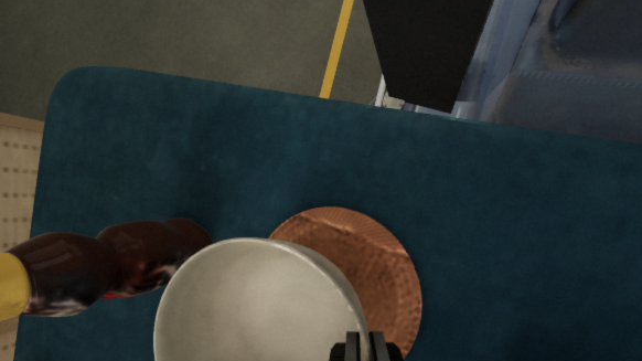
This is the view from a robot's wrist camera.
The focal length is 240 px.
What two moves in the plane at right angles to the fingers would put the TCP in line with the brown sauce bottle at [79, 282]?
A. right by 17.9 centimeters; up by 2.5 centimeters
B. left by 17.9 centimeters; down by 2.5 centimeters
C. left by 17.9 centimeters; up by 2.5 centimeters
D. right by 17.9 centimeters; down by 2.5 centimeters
C. left by 17.9 centimeters; up by 2.5 centimeters
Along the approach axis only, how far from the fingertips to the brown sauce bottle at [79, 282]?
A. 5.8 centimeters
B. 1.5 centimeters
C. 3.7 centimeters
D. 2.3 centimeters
C. 3.7 centimeters
